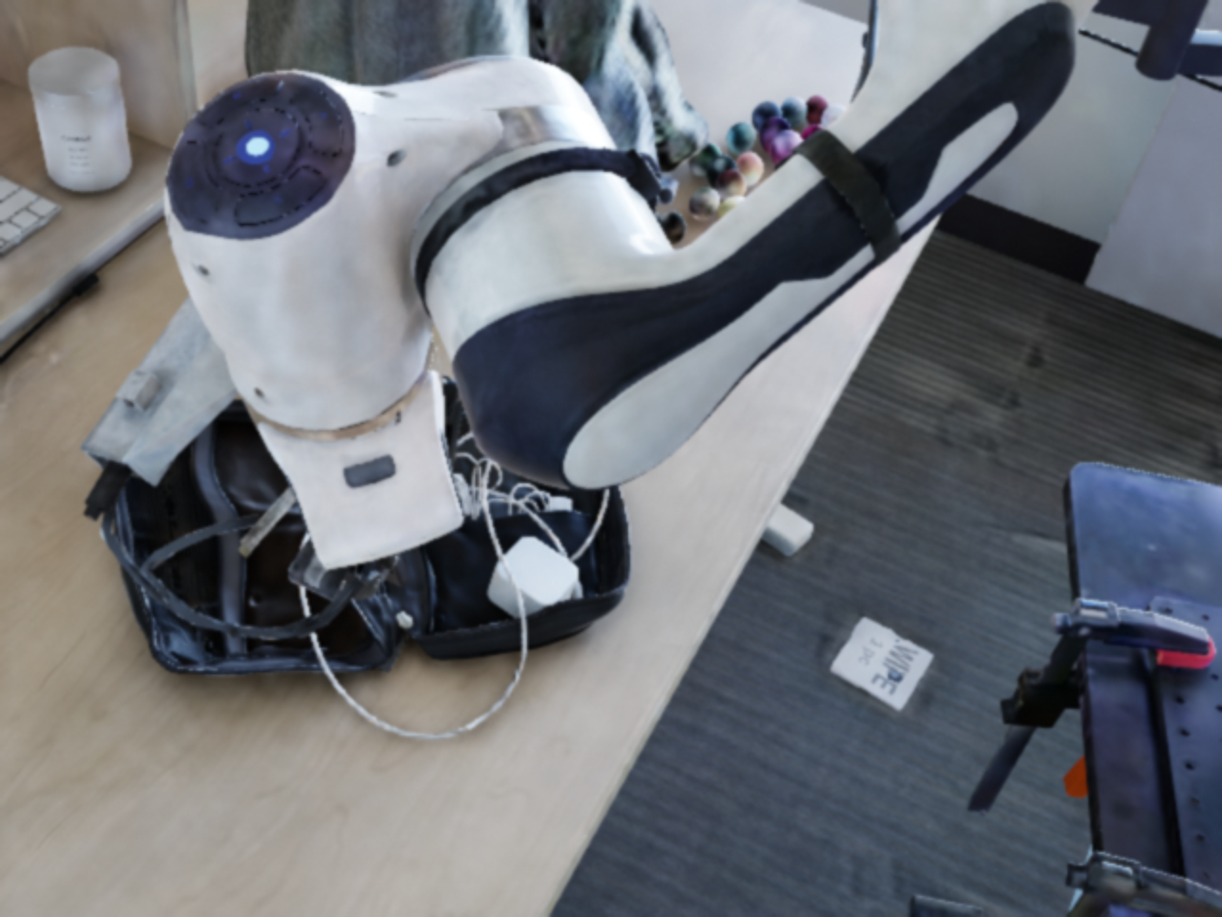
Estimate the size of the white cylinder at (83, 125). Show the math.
Real size ≈ 11.1 cm
Opposite edges: (68, 47), (97, 190)
Apparent size = √((97 − 68)² + (190 − 47)²) = 146 px
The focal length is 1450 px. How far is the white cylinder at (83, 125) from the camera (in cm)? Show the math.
Distance from the camera = focal length × real size ÷ apparent size = 1450 × 11.1 ÷ 146 = 110.2 cm
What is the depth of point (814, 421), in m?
1.110
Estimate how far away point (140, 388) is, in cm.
65.8
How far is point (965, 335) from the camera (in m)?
2.380
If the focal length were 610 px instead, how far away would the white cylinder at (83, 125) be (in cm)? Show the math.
Distance from the camera = focal length × real size ÷ apparent size = 610 × 11.1 ÷ 146 = 46.4 cm
